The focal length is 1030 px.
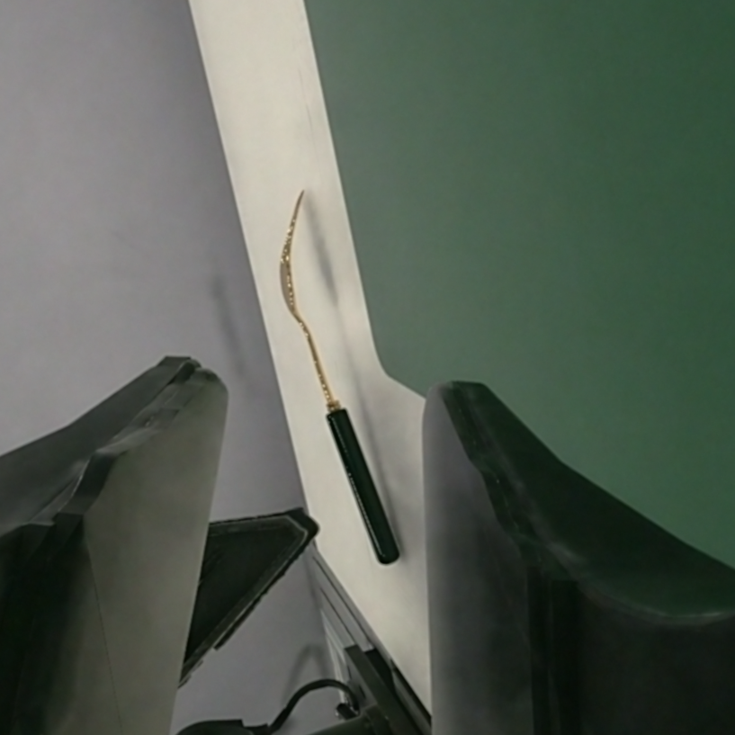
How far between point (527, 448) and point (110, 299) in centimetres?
73.4

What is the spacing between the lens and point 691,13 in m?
0.178

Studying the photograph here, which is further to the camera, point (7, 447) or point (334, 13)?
point (7, 447)

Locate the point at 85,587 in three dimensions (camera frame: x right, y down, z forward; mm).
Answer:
(-23, 18, 83)

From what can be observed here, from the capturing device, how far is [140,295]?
0.819 m

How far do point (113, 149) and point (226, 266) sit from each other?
122 millimetres

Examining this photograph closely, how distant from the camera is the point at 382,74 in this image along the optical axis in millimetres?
349

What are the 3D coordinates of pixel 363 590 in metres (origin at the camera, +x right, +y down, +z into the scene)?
(-0.003, 0.145, 0.666)

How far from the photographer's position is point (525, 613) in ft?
0.263

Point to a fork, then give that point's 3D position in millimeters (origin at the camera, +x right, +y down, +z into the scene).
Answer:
(343, 434), at (-12, 34, 517)

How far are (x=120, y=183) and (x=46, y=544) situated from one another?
76.0 centimetres

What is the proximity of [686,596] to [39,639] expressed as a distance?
0.047 m

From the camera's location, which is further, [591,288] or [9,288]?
[9,288]

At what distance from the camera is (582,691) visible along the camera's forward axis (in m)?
0.074

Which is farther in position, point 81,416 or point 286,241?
point 286,241

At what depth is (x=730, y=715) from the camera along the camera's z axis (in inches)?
1.90

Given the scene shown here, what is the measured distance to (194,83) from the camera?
80.7cm

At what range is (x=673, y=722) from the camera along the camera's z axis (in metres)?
0.055
